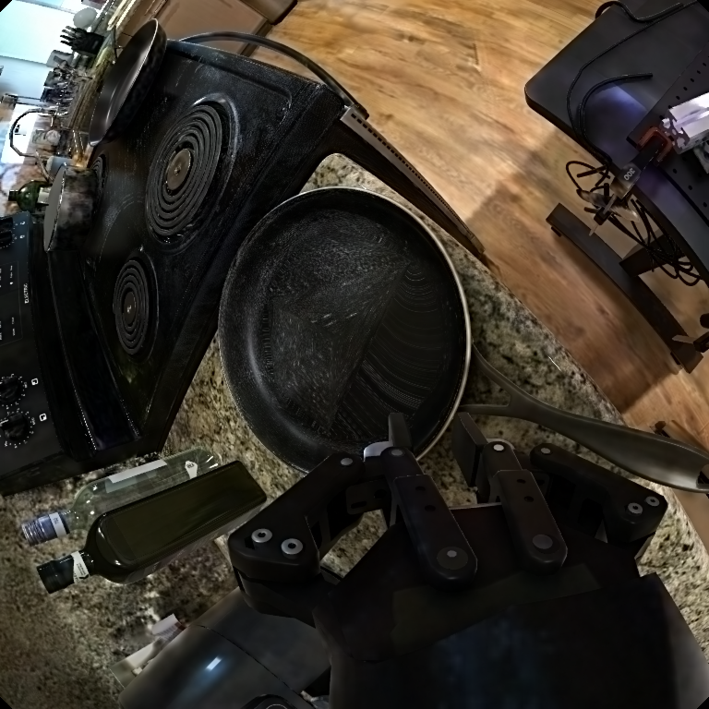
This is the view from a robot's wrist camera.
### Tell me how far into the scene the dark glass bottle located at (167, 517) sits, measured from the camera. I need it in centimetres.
I'd estimate 30.6 cm.

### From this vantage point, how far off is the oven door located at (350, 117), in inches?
I'd estimate 11.8 in.

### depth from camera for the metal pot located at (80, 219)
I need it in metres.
0.528 m from the camera.

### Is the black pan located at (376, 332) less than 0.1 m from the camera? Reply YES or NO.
NO

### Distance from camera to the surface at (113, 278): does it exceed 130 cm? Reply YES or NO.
NO

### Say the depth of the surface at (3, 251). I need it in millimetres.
About 463 mm from the camera.

